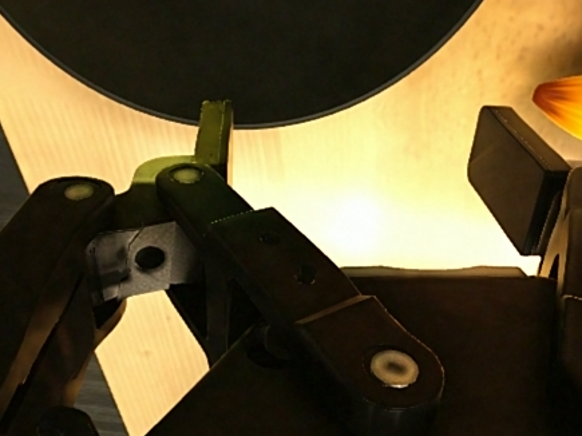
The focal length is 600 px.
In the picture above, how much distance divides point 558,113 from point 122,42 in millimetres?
174

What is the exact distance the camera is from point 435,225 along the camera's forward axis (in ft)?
1.000

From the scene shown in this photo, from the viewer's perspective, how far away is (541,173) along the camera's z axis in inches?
4.90

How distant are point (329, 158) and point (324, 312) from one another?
0.690 feet

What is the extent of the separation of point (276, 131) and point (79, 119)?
88 millimetres

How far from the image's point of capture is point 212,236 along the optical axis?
8.9 cm

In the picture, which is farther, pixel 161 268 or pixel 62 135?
pixel 62 135

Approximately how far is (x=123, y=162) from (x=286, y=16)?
103 millimetres

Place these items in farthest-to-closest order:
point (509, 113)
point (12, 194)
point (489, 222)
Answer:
1. point (12, 194)
2. point (489, 222)
3. point (509, 113)

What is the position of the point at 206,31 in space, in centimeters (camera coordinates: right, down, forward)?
(-3.2, -7.2, 22.9)

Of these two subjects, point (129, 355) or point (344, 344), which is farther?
point (129, 355)

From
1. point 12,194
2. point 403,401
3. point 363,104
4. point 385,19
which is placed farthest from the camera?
point 12,194

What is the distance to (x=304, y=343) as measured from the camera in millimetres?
72

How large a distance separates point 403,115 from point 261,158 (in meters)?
0.067

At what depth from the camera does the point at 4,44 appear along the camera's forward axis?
0.801ft

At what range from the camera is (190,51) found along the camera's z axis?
0.221 m

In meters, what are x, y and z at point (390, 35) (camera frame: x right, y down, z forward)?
(0.034, -0.062, 0.205)

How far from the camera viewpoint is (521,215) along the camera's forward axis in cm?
13.4

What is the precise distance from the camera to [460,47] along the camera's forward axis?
25.2 centimetres

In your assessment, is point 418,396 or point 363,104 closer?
point 418,396

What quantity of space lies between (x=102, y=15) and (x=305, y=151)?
109mm

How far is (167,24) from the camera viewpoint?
224mm

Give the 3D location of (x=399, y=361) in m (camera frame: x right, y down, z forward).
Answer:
(0.012, 0.016, 0.068)
